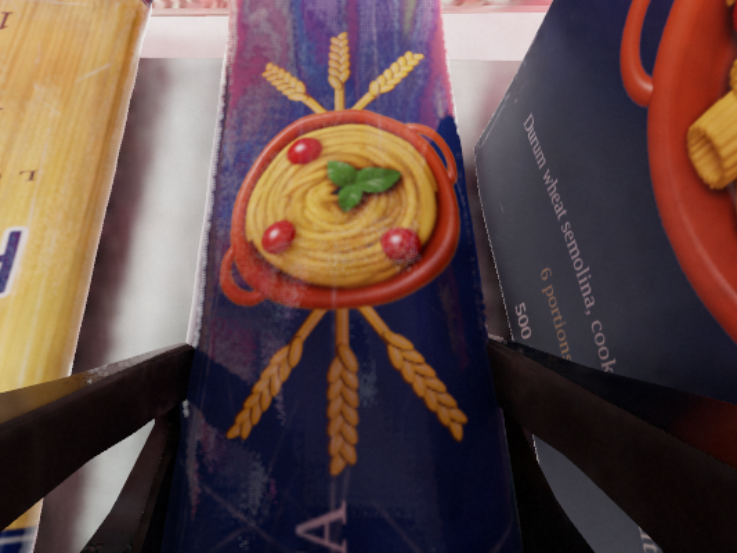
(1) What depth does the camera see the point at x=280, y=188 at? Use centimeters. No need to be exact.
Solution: approximately 9 cm
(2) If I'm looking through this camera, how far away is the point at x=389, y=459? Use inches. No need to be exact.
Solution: approximately 3 in
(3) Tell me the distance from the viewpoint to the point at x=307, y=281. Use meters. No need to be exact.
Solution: approximately 0.08 m
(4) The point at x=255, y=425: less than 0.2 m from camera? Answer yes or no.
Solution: yes
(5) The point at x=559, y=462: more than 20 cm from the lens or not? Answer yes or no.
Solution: no
